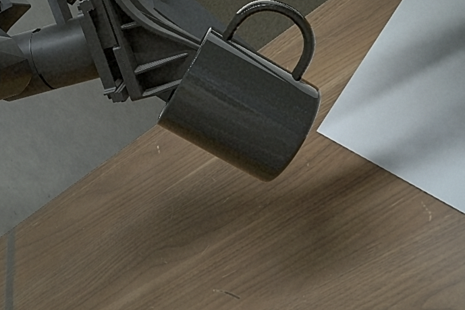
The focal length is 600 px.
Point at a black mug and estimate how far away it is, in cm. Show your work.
Pixel: (227, 95)
Endpoints: (216, 156), (296, 10)
Size in pixels = sqrt((296 - 216)^2 + (156 - 10)^2) = 166 px
Physical size: about 12.9 cm
Distance from the camera = focal length * physical size / size in pixels = 600 * 12.9 / 166 = 46.6 cm
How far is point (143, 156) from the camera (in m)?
0.819
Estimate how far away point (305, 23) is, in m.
0.460
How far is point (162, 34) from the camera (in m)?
0.506
